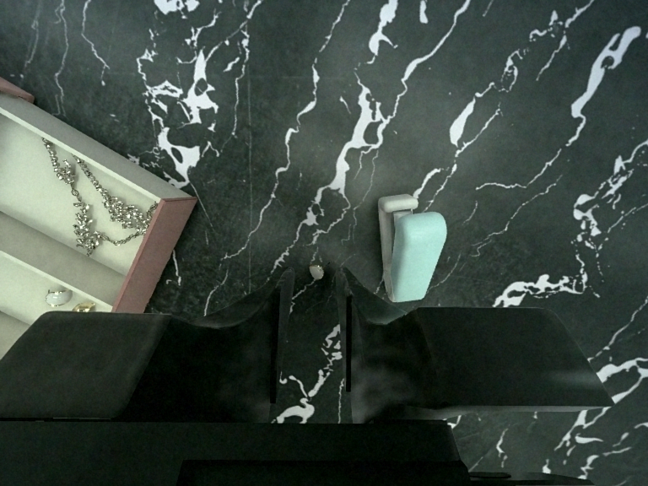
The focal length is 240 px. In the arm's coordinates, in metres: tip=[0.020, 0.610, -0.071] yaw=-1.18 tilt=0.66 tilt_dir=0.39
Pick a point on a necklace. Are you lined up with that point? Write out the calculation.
Necklace: pixel (67, 172)
Going straight down, the gripper lands at: (316, 252)
Gap right in the image ≈ -0.150 m
Gap up in the image ≈ 0.053 m
Image right, in the arm's axes = (cos(yaw), sin(yaw)) = (cos(-1.18), sin(-1.18)) = (0.381, -0.925)
Image up, in the arm's axes = (-sin(yaw), cos(yaw)) = (0.925, 0.381)
Move = gap right * image right + gap up * image up = -0.150 * (0.381, -0.925) + 0.053 * (0.925, 0.381) = (-0.008, 0.159) m
New position = tip + move = (0.020, 0.610) + (-0.008, 0.159) = (0.012, 0.769) m
Length of the move = sqrt((-0.008)^2 + 0.159^2) = 0.159 m
Lined up (within 0.02 m)? 0.159 >= 0.02, so no
